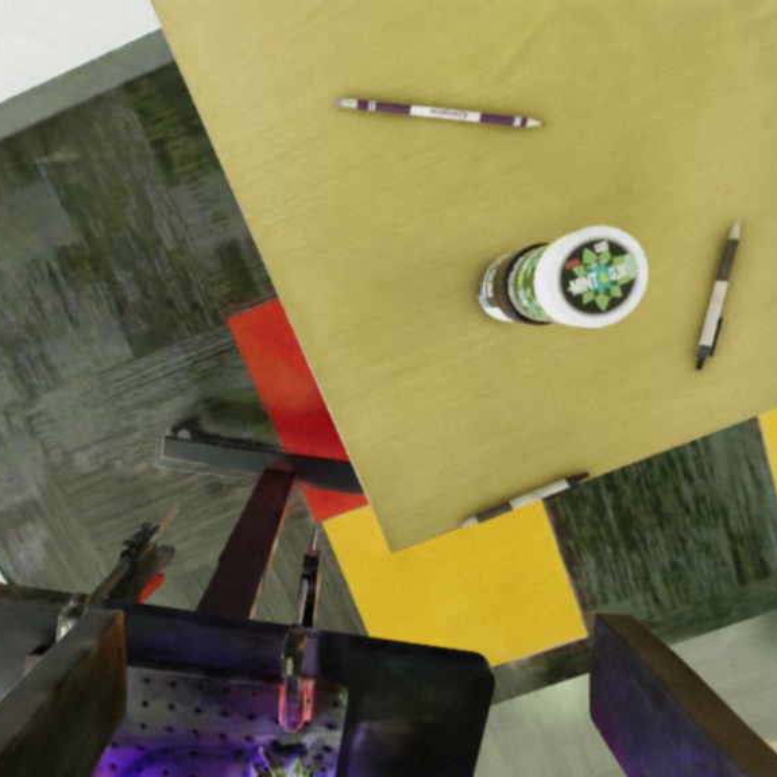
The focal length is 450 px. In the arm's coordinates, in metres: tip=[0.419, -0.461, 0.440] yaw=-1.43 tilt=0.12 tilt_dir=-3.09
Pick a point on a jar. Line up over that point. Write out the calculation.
Jar: pixel (483, 282)
Going straight down, the gripper lands at: (354, 377)
Error right in the picture ≈ 0.118 m
Error up in the picture ≈ 0.090 m
Picture right, in the arm's axes = (cos(yaw), sin(yaw)) = (cos(-1.43), sin(-1.43)) = (0.140, -0.990)
Picture up, in the arm's axes = (-sin(yaw), cos(yaw)) = (0.990, 0.140)
Move = error right × picture right + error up × picture up = 0.118 × (0.140, -0.990) + 0.090 × (0.990, 0.140) = (0.106, -0.104) m
Goal = tip + move = (0.419, -0.461) + (0.106, -0.104) = (0.525, -0.565) m
Distance to move = √(0.106² + (-0.104)²) = 0.148 m
Lined up before the move (within 0.02 m)? 0.148 ≥ 0.02, so no
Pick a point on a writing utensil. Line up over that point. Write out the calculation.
Writing utensil: pixel (344, 104)
Going straight down, the gripper lands at: (354, 377)
Error right in the picture ≈ -0.009 m
Error up in the picture ≈ 0.247 m
Picture right, in the arm's axes = (cos(yaw), sin(yaw)) = (cos(-1.43), sin(-1.43)) = (0.140, -0.990)
Picture up, in the arm's axes = (-sin(yaw), cos(yaw)) = (0.990, 0.140)
Move = error right × picture right + error up × picture up = -0.009 × (0.140, -0.990) + 0.247 × (0.990, 0.140) = (0.243, 0.043) m
Goal = tip + move = (0.419, -0.461) + (0.243, 0.043) = (0.662, -0.418) m
Distance to move = √(0.243² + 0.043²) = 0.247 m
Lined up before the move (within 0.02 m)? 0.247 ≥ 0.02, so no
